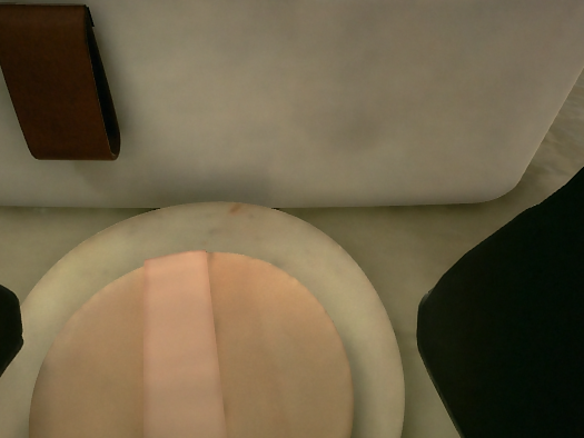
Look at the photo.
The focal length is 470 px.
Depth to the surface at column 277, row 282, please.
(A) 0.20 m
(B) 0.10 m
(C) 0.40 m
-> (B) 0.10 m
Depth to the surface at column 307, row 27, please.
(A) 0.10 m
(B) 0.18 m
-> (A) 0.10 m
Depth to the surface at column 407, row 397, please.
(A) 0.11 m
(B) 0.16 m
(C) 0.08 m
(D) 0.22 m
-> (A) 0.11 m
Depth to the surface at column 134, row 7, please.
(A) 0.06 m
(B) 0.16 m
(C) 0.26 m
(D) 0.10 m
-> (D) 0.10 m
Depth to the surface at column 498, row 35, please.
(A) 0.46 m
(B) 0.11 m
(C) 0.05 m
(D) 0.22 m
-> (B) 0.11 m
